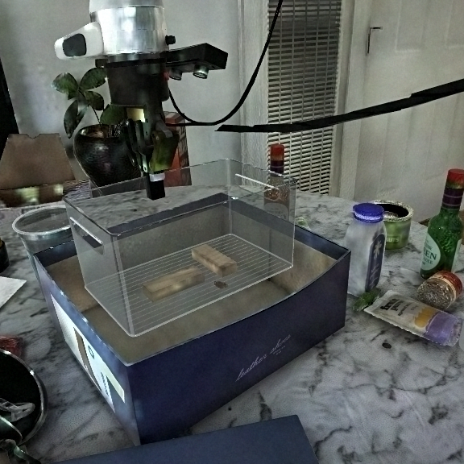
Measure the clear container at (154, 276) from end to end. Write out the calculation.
True span: about 27.3 cm
Edges: (81, 270), (294, 217)
Span in pixels = sqrt((294 - 81)^2 + (270 - 217)^2) = 219 px
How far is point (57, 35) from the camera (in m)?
1.323
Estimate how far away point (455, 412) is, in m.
0.456
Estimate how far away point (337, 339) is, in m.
0.566
